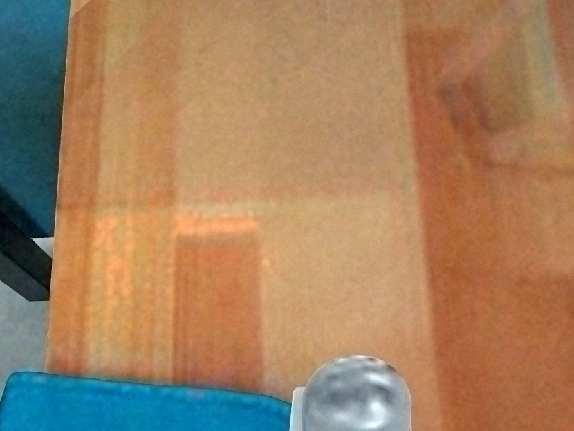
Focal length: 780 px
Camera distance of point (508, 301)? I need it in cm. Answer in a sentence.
Judging by eye, point (508, 301) is 26.6 cm from the camera.
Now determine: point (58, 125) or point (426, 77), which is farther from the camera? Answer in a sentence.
Of point (58, 125) and point (426, 77), the more remote from the camera is point (58, 125).
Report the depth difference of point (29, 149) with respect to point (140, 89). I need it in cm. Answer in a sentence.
Behind point (140, 89), at a greater camera distance, sits point (29, 149), by 31.4 cm.
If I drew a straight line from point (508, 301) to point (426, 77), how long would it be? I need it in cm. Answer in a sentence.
The distance from point (508, 301) to point (426, 77) is 9.1 cm.
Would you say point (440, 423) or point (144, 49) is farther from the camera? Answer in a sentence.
Between point (440, 423) and point (144, 49), the object deeper in the scene is point (144, 49).
